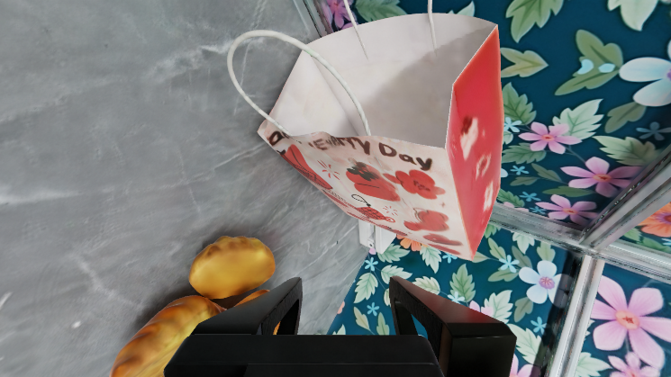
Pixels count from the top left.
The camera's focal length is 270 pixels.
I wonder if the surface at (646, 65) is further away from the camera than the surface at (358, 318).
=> no
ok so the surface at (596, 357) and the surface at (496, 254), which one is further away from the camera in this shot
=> The surface at (496, 254), I'd say.
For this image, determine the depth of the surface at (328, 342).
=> Around 72 millimeters.
